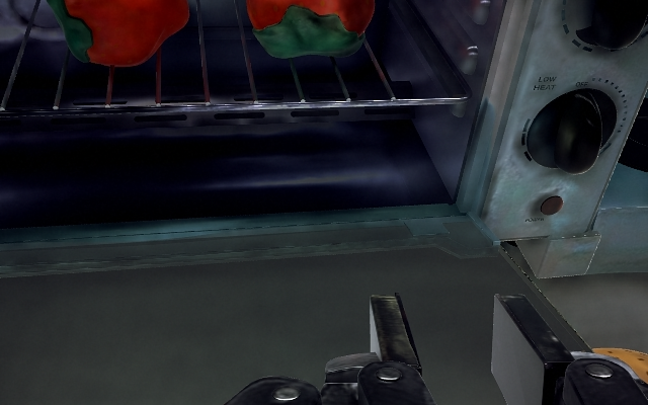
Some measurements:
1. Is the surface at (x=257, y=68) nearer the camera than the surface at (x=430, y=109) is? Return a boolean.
false
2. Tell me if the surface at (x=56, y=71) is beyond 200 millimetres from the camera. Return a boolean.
true
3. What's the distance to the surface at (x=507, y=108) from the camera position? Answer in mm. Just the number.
267
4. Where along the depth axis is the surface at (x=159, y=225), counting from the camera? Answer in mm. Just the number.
286
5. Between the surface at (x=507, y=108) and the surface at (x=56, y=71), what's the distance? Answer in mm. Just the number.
251
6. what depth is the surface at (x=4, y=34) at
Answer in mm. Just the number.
363
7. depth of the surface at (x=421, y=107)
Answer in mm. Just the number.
346
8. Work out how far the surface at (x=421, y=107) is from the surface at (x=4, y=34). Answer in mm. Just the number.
223
